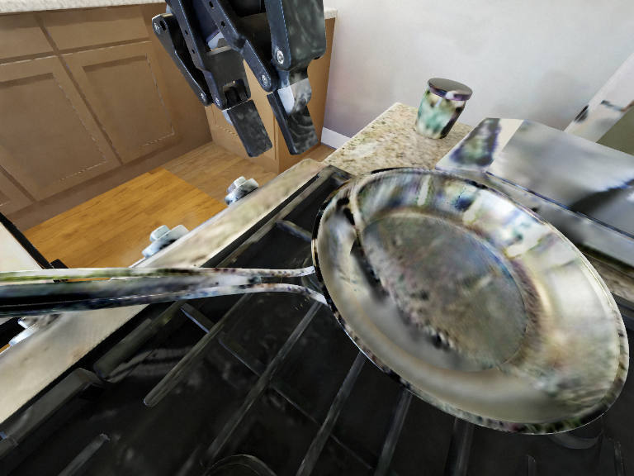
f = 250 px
What's the front-to-back distance from the grate at (138, 349) to the small cylindrical container at (447, 96), relative to the camera? Tell me briefly.

27.0 cm.

Does point (44, 160) or point (258, 21) sit farther from the camera? Answer in a sentence.

I'd go with point (44, 160).

In this picture, how far from the camera is the stove knob at (157, 238)? Answer in a sentence.

The depth is 28.8 cm.

whether point (27, 302) is farther from the viewer than the silver frying pan at (514, 322)

no

i need the depth for point (278, 135)
Answer in a sentence.

The camera is 167.5 cm from point (278, 135).

What's the depth to point (174, 284)? Answer in a sentence.

It's 15.0 cm away.

Depth comparison between point (543, 103) and point (210, 73): which is farther? Tell me briefly.

Probably point (543, 103).

I want to know how far the stove knob at (157, 238) is from point (174, 284). Answer in a sentence.

The distance is about 17.3 cm.

